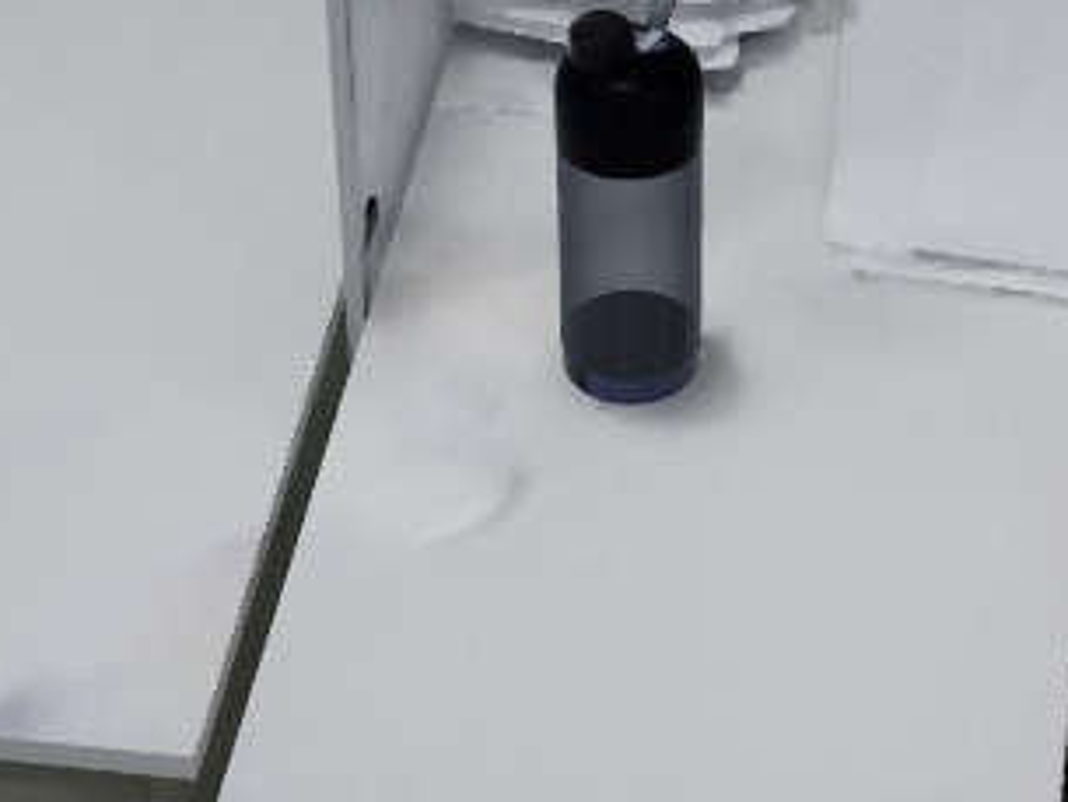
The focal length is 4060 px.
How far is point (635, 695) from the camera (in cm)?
198.6
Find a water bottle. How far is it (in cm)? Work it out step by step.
Position in the image: (635, 299)
Edge pixels: (561, 276), (702, 276)
Span in pixels = 702 - 561 = 141 px
Real span: about 7.4 cm
Depth = focal length * real span / span in pixels = 4060 * 7.4 / 141 = 213.1 cm
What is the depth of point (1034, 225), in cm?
225.2
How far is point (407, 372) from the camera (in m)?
2.181
